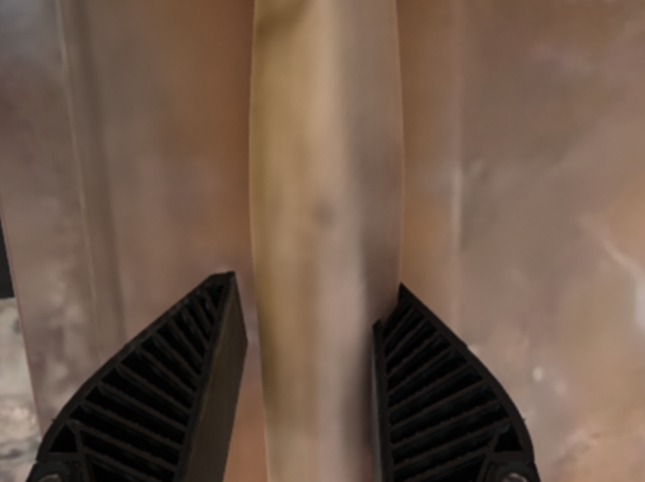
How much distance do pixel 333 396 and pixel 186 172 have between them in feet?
0.275

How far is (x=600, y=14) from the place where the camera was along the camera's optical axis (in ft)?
0.428

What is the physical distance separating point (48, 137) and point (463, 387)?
0.152m

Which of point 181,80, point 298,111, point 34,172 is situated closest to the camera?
point 298,111

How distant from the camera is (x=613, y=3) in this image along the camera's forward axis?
0.130 meters

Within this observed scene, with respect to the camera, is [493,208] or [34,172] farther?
[34,172]

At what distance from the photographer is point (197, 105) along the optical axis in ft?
0.464

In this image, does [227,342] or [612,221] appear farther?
[612,221]

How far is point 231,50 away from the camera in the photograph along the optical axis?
0.451 ft

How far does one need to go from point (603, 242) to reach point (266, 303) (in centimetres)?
11.0

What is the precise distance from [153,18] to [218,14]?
0.019 meters

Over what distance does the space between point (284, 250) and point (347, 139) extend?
0.024 metres

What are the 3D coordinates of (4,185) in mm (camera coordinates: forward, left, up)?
(166, 107, 19)

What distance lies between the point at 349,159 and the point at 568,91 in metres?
0.089

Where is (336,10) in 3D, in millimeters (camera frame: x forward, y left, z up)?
(80, -2, 40)

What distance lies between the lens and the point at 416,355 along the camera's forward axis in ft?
0.294

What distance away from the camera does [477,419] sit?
83mm

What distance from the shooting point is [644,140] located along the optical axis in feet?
0.450

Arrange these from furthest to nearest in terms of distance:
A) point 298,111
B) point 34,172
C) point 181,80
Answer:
point 34,172, point 181,80, point 298,111

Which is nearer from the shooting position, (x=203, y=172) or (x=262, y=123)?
(x=262, y=123)

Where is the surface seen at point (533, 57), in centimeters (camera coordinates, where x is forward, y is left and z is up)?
(13.4, -6.1, 5.3)

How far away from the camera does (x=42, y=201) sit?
0.546ft

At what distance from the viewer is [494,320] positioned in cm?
15.2
